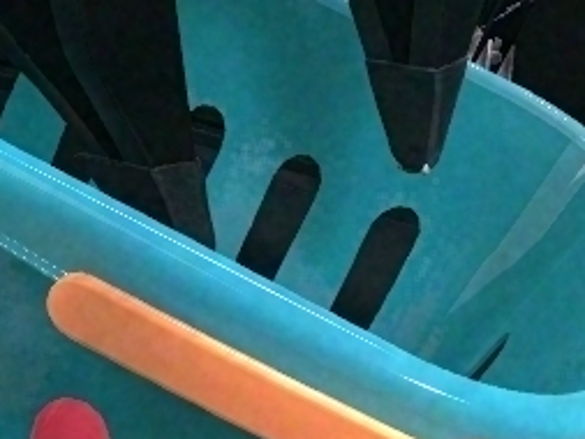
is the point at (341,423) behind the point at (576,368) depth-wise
no

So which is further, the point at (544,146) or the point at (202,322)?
point at (544,146)

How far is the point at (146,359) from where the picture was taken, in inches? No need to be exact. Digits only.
7

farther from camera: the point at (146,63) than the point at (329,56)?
no

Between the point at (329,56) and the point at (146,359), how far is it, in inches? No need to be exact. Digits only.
7

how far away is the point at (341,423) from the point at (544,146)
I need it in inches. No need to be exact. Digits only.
7

